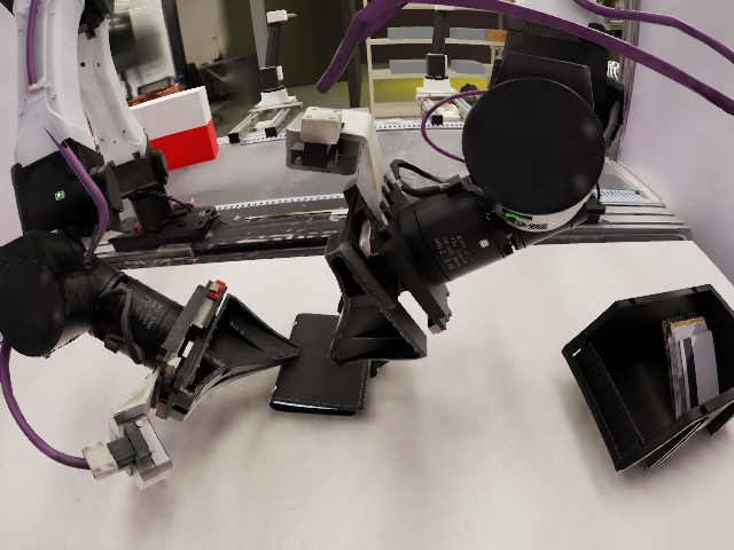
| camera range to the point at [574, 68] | 0.115 m |
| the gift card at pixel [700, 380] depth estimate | 0.228 m |
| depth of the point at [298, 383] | 0.295 m |
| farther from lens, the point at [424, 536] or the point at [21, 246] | the point at [424, 536] |
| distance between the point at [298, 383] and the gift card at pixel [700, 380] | 0.367 m |
